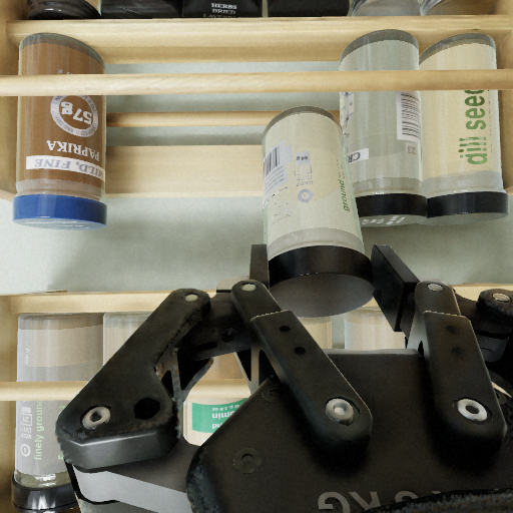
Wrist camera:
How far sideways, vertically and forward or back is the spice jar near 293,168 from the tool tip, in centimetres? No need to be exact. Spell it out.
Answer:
One centimetre left, then four centimetres up, then three centimetres forward
